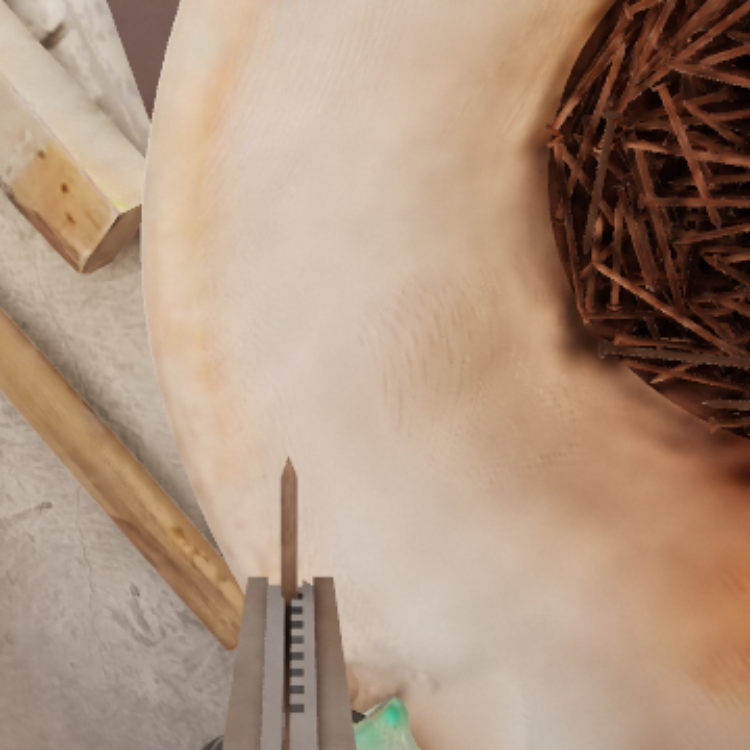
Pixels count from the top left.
Give the vertical distance between the gripper's pointing direction and the stained wooden batten near (57, 126) in the hand-mounted camera view. I need it in centimeters.
up 3.6 cm

Please report the left/right offset of the stained wooden batten near (57, 126) from the gripper. I need it in centimeters.
left 10.4 cm

Measured only along the gripper's pointing direction, how far away from the fingertips is the stained wooden batten near (57, 126) (centimeters)?
30.5 cm

